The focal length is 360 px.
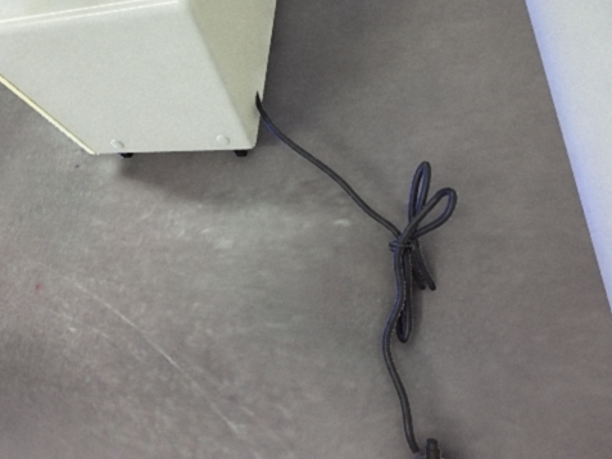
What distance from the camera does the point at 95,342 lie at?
0.352 metres

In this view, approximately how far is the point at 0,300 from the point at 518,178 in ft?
1.871

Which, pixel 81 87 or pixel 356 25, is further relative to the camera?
pixel 356 25

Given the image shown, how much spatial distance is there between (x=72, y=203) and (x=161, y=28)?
28.6 cm

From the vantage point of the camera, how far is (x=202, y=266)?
370mm

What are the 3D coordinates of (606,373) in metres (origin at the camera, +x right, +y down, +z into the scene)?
(0.225, 0.109, 0.313)

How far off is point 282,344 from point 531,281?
8.79 inches

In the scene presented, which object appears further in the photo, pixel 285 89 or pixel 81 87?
pixel 285 89

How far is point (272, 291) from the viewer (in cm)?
35.5

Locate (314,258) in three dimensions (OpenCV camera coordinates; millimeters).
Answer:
(5, 28, 363)

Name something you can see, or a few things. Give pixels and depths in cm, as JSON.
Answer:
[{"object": "black power cord", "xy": [409, 242], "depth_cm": 32.9}]

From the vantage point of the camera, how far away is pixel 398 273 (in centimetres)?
32.1

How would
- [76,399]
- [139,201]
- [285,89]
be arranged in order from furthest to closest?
1. [285,89]
2. [139,201]
3. [76,399]

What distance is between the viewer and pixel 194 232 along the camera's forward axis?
384 mm

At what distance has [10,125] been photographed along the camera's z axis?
0.468 m

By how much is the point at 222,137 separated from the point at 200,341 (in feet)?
0.663

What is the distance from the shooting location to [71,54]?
25.1cm

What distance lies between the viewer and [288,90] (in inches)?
17.21
